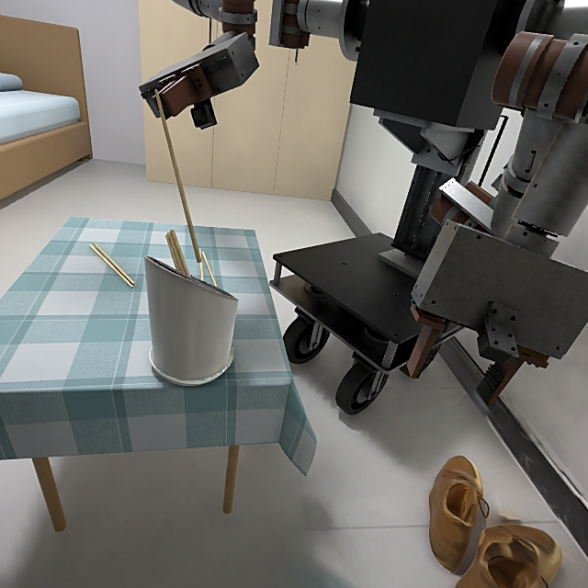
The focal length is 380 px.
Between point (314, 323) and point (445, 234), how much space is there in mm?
835

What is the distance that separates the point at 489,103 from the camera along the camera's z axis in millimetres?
773

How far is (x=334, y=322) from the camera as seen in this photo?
102.4 centimetres

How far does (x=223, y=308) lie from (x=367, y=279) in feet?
2.183

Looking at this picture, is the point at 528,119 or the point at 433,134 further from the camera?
the point at 433,134

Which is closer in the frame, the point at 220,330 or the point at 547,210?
the point at 547,210

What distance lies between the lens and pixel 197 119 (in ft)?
1.675

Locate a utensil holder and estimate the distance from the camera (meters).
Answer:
[175,314], 0.456 meters

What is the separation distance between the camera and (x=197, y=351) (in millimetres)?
490

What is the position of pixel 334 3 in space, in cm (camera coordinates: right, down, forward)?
(9.7, -68.8, 89.4)

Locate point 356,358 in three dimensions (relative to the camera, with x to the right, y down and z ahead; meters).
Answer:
(0.173, 0.178, 1.037)

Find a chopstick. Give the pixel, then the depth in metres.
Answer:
(194, 239), 0.470 metres

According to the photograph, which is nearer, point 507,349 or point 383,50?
point 507,349

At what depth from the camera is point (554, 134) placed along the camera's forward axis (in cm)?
34.7

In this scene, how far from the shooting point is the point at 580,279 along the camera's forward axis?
1.085 ft

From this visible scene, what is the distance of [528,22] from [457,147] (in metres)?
0.334

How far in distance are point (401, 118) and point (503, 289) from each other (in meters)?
0.621

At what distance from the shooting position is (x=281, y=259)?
1.099 m

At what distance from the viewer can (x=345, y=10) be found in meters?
0.842

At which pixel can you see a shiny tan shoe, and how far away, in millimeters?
(445, 537), 773 millimeters
